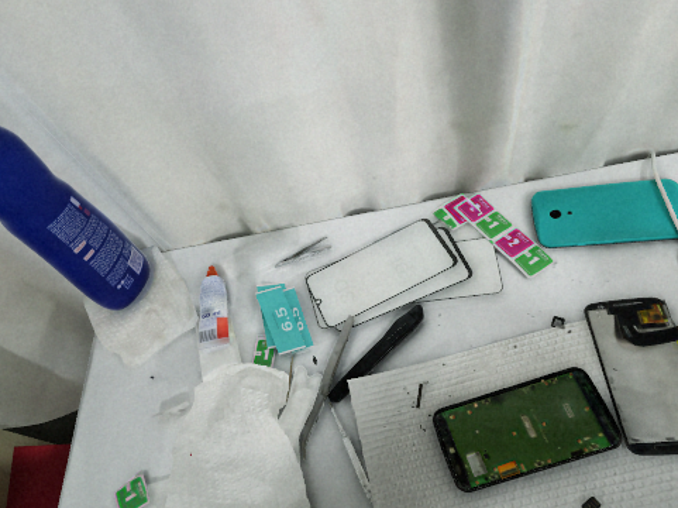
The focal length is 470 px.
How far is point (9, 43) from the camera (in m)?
0.353
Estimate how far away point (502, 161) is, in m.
0.516
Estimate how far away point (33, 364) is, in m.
0.842
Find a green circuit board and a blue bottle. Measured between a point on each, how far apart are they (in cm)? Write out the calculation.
Green circuit board: pixel (503, 438), depth ≈ 39.4 cm
Blue bottle: pixel (100, 265), depth ≈ 50.3 cm
Offset in the image plane ≈ 42.1 cm
Depth offset = 50.3 − 39.4 = 10.9 cm
Distance = √(offset in the image plane² + depth offset²) = √(42.1² + 10.9²) = 43.5 cm
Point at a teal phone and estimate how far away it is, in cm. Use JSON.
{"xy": [560, 223], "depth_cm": 47.9}
